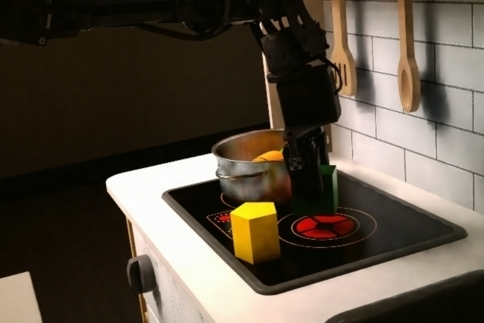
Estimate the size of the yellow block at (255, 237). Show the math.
Real span ≈ 5.2 cm
Edges: (252, 202), (258, 263)
Apparent span = √((258 − 252)² + (263 − 202)²) = 61 px
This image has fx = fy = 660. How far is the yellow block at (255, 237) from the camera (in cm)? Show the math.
Distance = focal length × real span ÷ apparent span = 660 × 5.2 ÷ 61 = 56.3 cm
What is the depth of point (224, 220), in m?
0.638
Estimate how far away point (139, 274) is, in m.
0.695
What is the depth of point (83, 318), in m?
1.618
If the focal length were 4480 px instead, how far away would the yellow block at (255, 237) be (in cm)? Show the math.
Distance = focal length × real span ÷ apparent span = 4480 × 5.2 ÷ 61 = 381.9 cm
